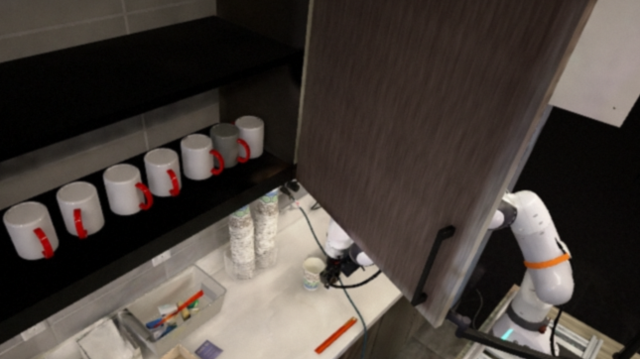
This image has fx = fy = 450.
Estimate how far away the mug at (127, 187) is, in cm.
104.7
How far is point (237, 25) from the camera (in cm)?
119.9
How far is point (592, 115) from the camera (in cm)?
179.7
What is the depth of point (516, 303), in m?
1.536
